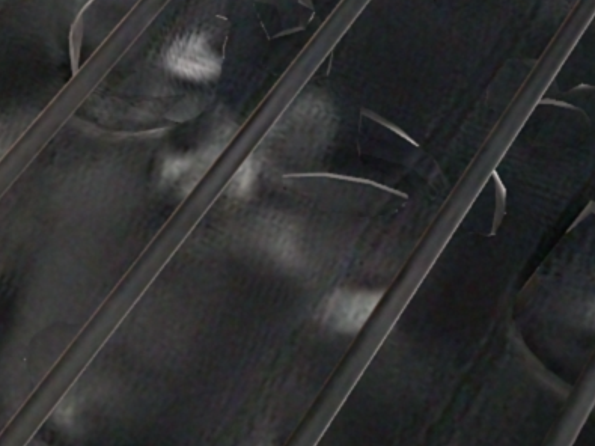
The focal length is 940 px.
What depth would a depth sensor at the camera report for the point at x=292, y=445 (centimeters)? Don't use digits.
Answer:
eleven centimetres
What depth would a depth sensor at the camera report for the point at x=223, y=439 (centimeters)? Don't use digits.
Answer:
fourteen centimetres
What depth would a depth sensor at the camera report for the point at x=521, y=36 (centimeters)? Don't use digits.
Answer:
eighteen centimetres
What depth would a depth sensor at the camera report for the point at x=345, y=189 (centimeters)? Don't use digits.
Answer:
sixteen centimetres
